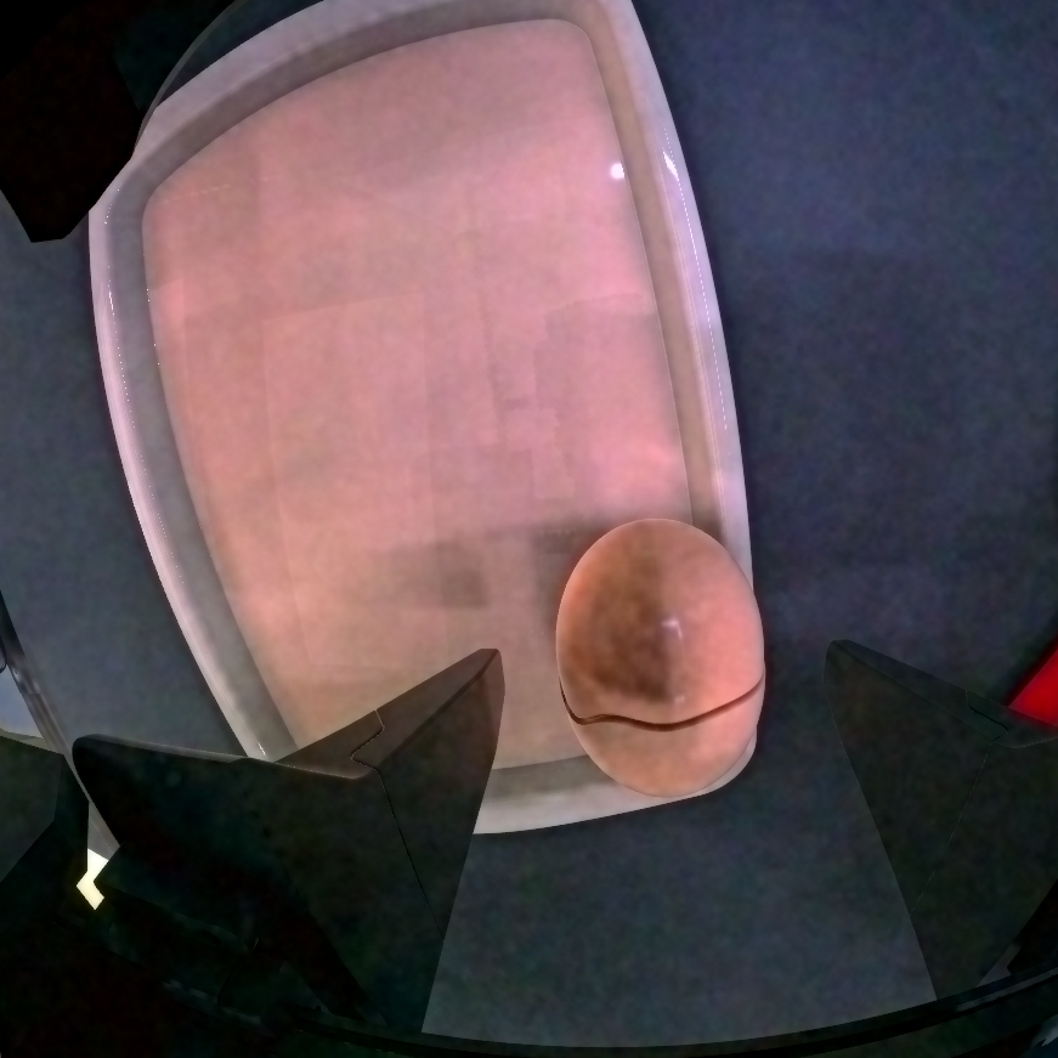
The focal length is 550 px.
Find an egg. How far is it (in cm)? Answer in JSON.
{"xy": [632, 621], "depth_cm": 8.9}
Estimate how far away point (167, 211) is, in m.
0.086
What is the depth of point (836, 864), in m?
0.172
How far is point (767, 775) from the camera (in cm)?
15.4
